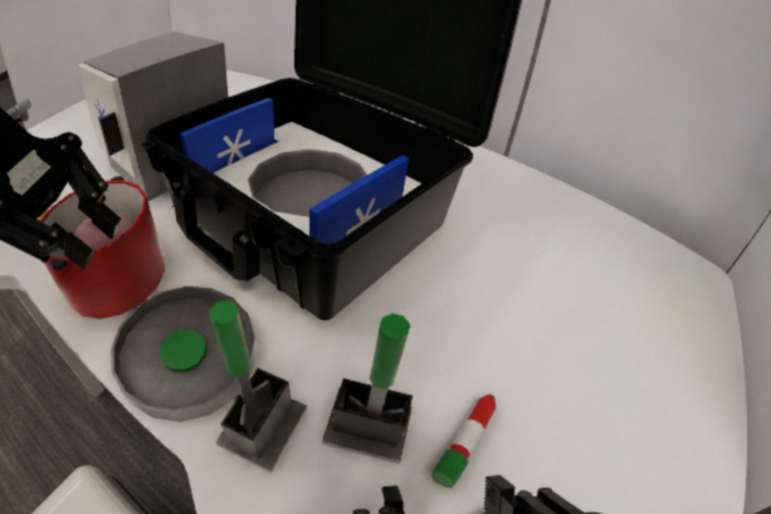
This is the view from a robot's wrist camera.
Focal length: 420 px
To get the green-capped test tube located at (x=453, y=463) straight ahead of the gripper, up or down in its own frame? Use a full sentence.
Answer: For pointing at the green-capped test tube located at (x=453, y=463), the required vertical shift in the gripper frame is down.
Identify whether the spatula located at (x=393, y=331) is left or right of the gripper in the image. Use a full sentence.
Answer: Relative to my fingers, the spatula located at (x=393, y=331) is on my left.
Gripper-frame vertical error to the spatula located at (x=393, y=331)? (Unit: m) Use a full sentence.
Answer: In the tool frame, the spatula located at (x=393, y=331)'s up/down displacement from the approach line is 0.081 m up.
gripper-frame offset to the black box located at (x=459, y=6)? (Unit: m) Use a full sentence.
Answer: Using the gripper's own axes, the move from the fingertips to the black box located at (x=459, y=6) is 0.068 m right, 0.390 m up and 0.129 m forward.
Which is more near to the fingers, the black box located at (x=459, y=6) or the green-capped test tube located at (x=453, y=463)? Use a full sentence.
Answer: Of the green-capped test tube located at (x=453, y=463) and the black box located at (x=459, y=6), the fingertips are closer to the green-capped test tube.
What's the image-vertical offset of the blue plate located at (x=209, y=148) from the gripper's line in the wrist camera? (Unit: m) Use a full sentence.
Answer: The vertical component of the blue plate located at (x=209, y=148)'s offset from the gripper axis, in the wrist image, is 0.270 m up.
